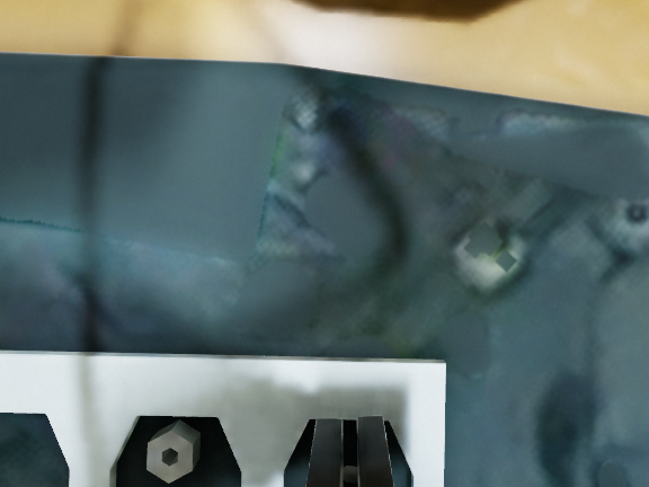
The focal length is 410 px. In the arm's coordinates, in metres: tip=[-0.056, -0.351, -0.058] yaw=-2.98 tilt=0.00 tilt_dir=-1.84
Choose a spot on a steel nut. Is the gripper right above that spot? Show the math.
Steel nut: at (170, 463)
Where the gripper would land: (349, 422)
Gap right in the image ≈ -0.052 m
Gap up in the image ≈ -0.010 m
Image right, in the arm's axes = (cos(yaw), sin(yaw)) = (cos(-2.98), sin(-2.98)) = (-0.987, -0.161)
Image up, in the arm's axes = (-sin(yaw), cos(yaw)) = (0.161, -0.987)
Move = gap right × image right + gap up × image up = -0.052 × (-0.987, -0.161) + (-0.010) × (0.161, -0.987) = (0.050, 0.018) m
Goal = tip + move = (-0.056, -0.351) + (0.050, 0.018) = (-0.006, -0.333) m
Distance to move = √(0.050² + 0.018²) = 0.053 m
Lined up (within 0.02 m)? 0.053 ≥ 0.02, so no
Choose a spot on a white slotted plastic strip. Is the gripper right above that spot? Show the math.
White slotted plastic strip: at (76, 388)
Where the gripper would land: (349, 422)
Gap right in the image ≈ -0.080 m
Gap up in the image ≈ 0.012 m
Image right, in the arm's axes = (cos(yaw), sin(yaw)) = (cos(-2.98), sin(-2.98)) = (-0.987, -0.161)
Image up, in the arm's axes = (-sin(yaw), cos(yaw)) = (0.161, -0.987)
Move = gap right × image right + gap up × image up = -0.080 × (-0.987, -0.161) + 0.012 × (0.161, -0.987) = (0.081, 0.001) m
Goal = tip + move = (-0.056, -0.351) + (0.081, 0.001) = (0.025, -0.350) m
Distance to move = √(0.081² + 0.001²) = 0.081 m
Lined up (within 0.02 m)? 0.081 ≥ 0.02, so no
